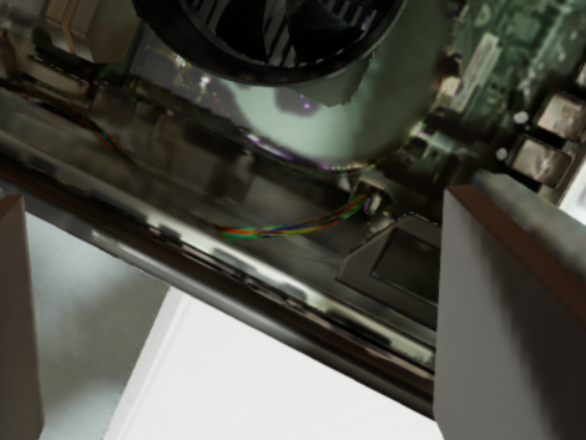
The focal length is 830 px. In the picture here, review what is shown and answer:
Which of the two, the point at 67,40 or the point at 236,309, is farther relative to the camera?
the point at 67,40

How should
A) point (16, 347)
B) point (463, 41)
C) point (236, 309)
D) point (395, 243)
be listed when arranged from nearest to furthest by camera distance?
point (16, 347) < point (236, 309) < point (463, 41) < point (395, 243)

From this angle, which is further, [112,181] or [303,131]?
[303,131]

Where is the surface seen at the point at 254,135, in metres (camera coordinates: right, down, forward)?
(-0.016, -0.036, 0.352)

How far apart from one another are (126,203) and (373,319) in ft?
0.30

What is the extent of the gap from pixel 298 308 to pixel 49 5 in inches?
5.55

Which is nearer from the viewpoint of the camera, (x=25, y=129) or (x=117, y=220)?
(x=117, y=220)

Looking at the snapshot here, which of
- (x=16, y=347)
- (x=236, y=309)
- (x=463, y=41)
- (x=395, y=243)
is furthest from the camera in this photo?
(x=395, y=243)

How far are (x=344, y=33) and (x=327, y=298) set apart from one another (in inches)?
3.69

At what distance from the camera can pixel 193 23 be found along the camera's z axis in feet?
0.97

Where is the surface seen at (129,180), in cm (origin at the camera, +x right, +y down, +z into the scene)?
(-6.5, -1.6, 32.6)

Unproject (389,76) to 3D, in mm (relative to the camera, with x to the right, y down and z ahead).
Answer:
(39, -58, 341)

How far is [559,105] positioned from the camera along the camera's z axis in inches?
12.70

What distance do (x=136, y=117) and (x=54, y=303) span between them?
0.59 meters

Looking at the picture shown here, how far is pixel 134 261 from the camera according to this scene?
0.904 feet

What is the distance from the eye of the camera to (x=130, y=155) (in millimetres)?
363

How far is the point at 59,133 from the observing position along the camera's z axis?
342 mm

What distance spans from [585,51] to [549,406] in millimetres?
294

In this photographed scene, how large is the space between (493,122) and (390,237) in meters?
0.09

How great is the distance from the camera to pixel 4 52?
36.8 centimetres

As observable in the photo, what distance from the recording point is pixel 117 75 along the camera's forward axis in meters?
0.35

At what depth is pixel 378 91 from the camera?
34.2 centimetres

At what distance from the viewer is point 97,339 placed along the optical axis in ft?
2.97
